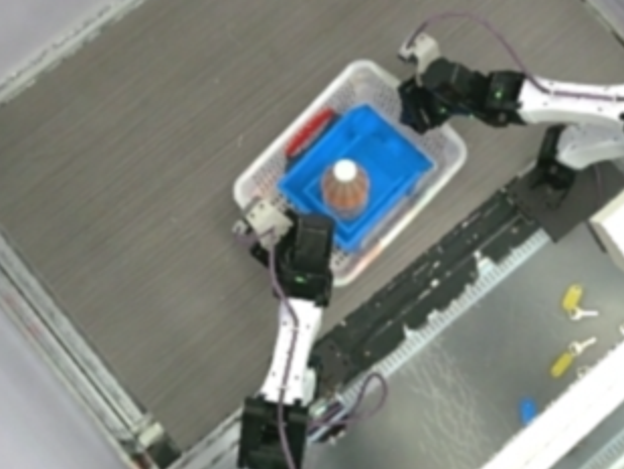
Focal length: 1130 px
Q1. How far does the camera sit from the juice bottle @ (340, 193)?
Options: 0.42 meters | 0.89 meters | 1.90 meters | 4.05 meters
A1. 1.90 meters

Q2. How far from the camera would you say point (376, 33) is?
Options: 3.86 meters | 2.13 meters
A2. 2.13 meters

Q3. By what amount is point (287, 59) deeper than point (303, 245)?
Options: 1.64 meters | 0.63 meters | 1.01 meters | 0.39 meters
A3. 0.39 meters

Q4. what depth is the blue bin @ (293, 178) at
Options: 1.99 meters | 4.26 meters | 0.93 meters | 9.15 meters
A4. 1.99 meters

